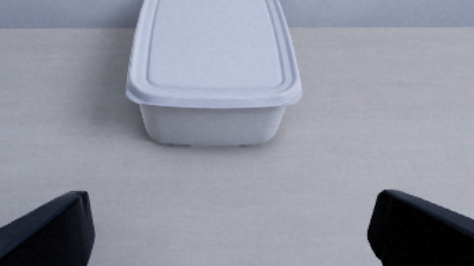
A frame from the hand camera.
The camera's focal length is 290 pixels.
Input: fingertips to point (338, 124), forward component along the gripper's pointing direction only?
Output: Approx. 7.1 inches.
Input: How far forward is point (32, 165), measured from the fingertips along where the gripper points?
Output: Approx. 5.5 inches.
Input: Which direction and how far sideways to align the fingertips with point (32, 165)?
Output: Left 6.0 inches.
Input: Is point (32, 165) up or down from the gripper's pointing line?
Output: Down.
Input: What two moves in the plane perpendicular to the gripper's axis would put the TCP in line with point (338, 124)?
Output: Right 4.7 inches, down 0.8 inches.
